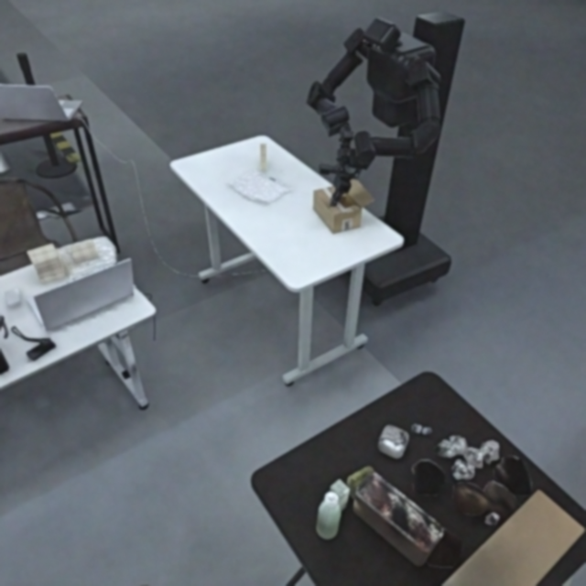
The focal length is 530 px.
which is deeper the point at (24, 484) or the green bottle seen at (329, 526) Answer: point at (24, 484)
How far is the carton seen at (520, 557) away from the laptop seen at (43, 105) in feet? Digits only. Answer: 9.1
What's the depth of the carton seen at (520, 557) in this frame in feet? Digits only. Answer: 3.5
Can you tell me whether the laptop seen at (43, 105) or the parcel seen at (82, 255) is closer to the camera? Answer: parcel
From the camera's point of view, which is nearer: the dark rectangular container seen at (385, 516) or the gray-white rounded block seen at (396, 446)? Answer: dark rectangular container
Of the point at (400, 85) and the point at (240, 351), which one is farther from the camera? Answer: point at (240, 351)
Which sits closer to the camera, the point at (250, 429) or the point at (9, 309), in this frame? Answer: point at (9, 309)
